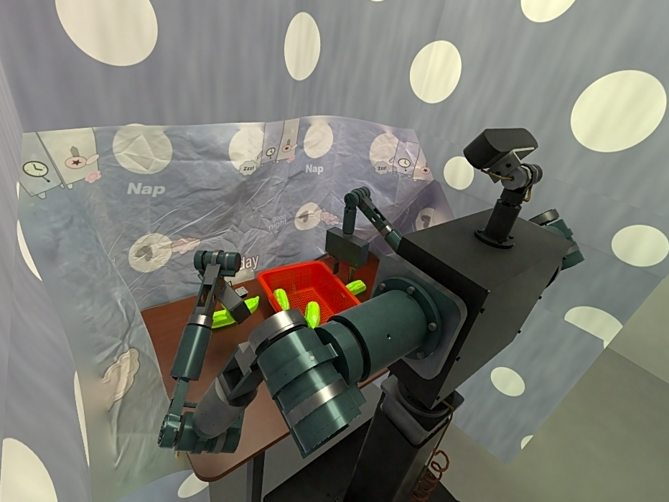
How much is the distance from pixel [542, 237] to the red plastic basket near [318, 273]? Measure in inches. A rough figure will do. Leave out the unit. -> 32
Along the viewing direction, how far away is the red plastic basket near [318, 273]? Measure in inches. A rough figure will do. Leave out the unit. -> 51
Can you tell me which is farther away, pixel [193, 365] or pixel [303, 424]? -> pixel [193, 365]
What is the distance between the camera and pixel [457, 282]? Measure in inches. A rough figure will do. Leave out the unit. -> 19
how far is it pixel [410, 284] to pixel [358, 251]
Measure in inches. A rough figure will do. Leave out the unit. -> 24
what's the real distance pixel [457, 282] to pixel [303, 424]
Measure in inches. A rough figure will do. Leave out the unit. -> 11
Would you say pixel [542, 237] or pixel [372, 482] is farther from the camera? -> pixel [372, 482]
